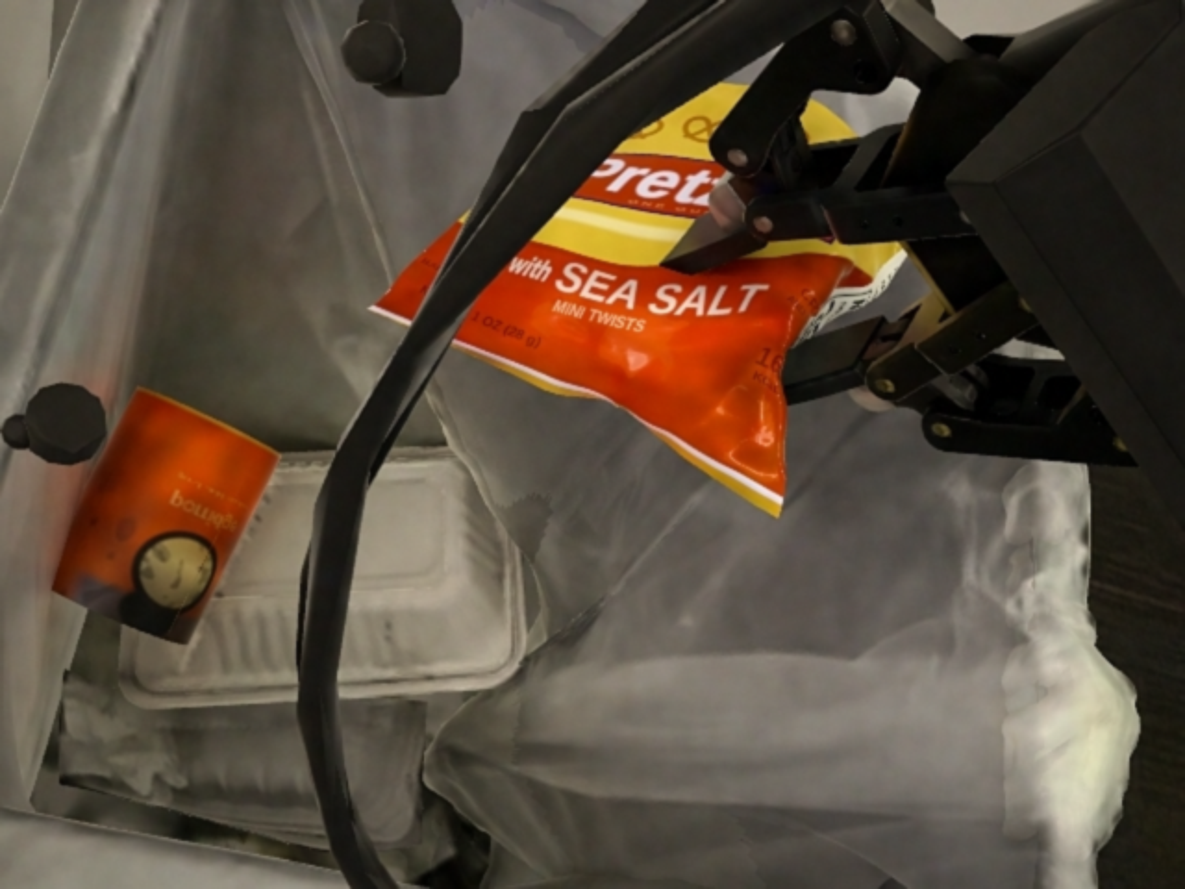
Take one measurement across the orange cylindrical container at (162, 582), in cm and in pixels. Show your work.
Physical span ≈ 10.2 cm
Edge pixels: (109, 618), (210, 417)
Apparent span = √((210 - 109)² + (618 - 417)²) = 225 px
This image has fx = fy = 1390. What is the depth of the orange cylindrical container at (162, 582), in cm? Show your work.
Distance from the camera = focal length · physical span / apparent span = 1390 · 10.2 / 225 = 63.0 cm
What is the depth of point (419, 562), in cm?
75.1
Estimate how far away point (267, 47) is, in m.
0.563
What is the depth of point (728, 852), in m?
0.590
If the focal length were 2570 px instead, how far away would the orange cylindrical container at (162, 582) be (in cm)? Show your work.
Distance from the camera = focal length · physical span / apparent span = 2570 · 10.2 / 225 = 116.5 cm
